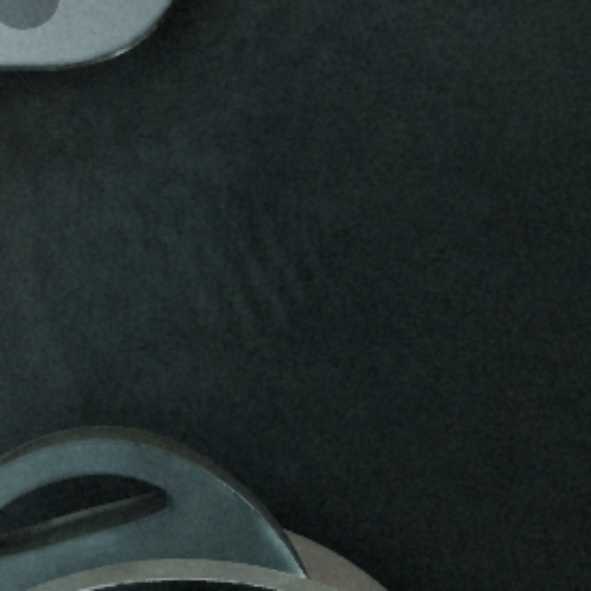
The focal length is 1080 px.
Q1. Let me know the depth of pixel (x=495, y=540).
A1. ~21.0 centimeters.

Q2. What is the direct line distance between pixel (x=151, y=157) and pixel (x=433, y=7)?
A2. ~5.9 centimeters.

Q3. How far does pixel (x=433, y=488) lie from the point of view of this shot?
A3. ~20.8 centimeters.

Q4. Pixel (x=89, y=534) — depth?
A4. ~15.4 centimeters.

